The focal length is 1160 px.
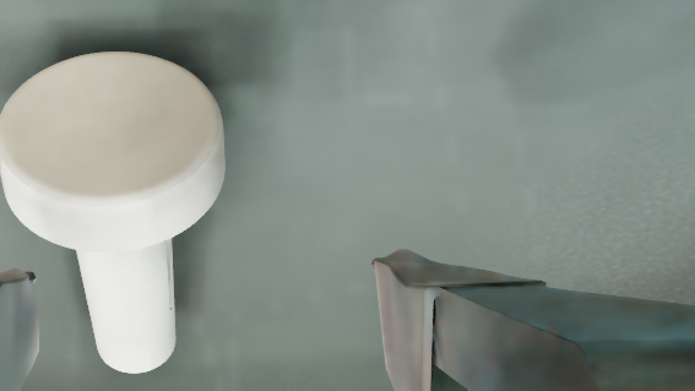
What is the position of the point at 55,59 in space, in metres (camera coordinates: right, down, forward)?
(-0.047, -0.022, 0.184)

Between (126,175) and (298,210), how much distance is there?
4.8 centimetres

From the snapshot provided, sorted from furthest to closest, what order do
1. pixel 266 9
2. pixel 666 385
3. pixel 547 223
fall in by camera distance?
pixel 547 223 → pixel 266 9 → pixel 666 385

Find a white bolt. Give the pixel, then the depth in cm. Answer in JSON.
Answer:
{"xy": [137, 123], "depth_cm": 16.9}

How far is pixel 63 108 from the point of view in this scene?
0.170m

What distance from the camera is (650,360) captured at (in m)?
0.085

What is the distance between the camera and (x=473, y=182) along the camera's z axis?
0.203 m

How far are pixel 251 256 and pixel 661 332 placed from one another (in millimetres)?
124

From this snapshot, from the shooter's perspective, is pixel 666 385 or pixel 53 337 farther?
pixel 53 337

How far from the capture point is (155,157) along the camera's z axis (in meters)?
0.164

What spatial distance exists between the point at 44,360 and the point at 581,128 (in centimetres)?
10.9

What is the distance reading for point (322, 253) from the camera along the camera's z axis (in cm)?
21.0

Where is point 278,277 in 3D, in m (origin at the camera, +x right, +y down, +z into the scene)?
(-0.013, 0.015, 0.212)

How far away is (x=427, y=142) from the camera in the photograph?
0.198 metres

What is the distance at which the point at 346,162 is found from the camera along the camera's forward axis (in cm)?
19.9

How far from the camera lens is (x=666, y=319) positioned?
10.0cm

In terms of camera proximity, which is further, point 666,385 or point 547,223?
point 547,223

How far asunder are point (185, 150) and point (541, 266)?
79mm
